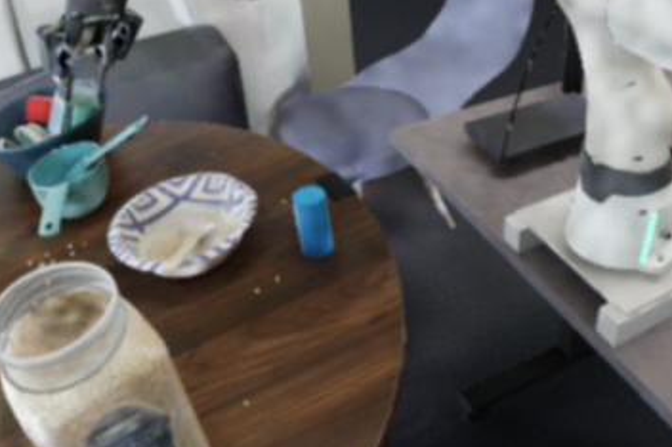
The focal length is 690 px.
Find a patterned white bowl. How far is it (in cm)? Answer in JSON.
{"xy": [149, 228], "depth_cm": 64.8}
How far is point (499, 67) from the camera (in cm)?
226.5
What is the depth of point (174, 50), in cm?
188.2
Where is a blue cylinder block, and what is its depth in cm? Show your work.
Position in the image: (314, 234)
Edges: (307, 187), (319, 257)
Size in the image = √((319 - 307)² + (257 - 187)²) = 71 px
Real size ≈ 6.5 cm
Distance from the camera = focal length · real size / size in the image = 690 · 6.5 / 71 = 63.2 cm
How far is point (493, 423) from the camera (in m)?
1.75
